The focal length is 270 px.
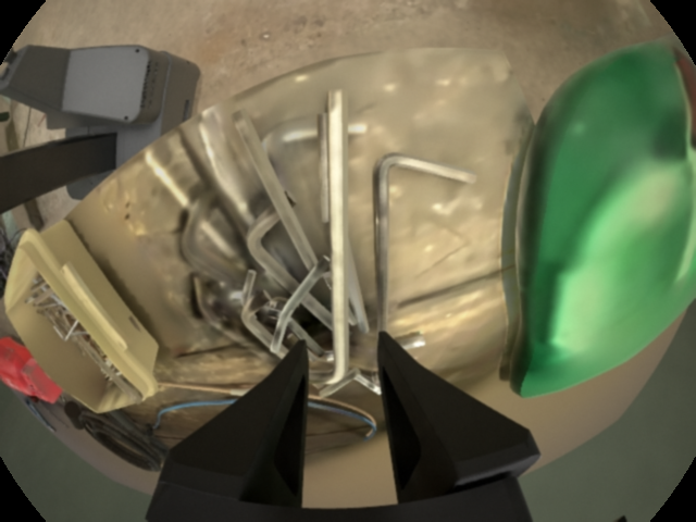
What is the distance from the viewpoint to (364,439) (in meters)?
0.252

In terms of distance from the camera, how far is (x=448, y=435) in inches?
1.71

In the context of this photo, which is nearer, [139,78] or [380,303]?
[380,303]

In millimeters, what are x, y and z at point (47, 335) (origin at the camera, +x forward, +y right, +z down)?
(151, -308, 76)

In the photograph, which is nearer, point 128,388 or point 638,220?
point 638,220

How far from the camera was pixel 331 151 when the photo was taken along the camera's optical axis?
0.381ft

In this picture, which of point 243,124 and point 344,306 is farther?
point 344,306

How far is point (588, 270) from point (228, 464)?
0.580 feet

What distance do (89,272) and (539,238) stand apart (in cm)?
29.5

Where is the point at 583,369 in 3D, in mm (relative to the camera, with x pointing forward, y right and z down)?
(144, 180, 83)

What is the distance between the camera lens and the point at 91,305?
0.389 feet

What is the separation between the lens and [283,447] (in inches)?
3.22

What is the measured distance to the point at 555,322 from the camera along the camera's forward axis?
0.466 feet

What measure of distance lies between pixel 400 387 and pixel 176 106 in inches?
36.72

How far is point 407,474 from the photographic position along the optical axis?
73mm

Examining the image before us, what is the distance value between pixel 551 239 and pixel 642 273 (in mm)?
69

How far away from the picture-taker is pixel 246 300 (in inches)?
6.40
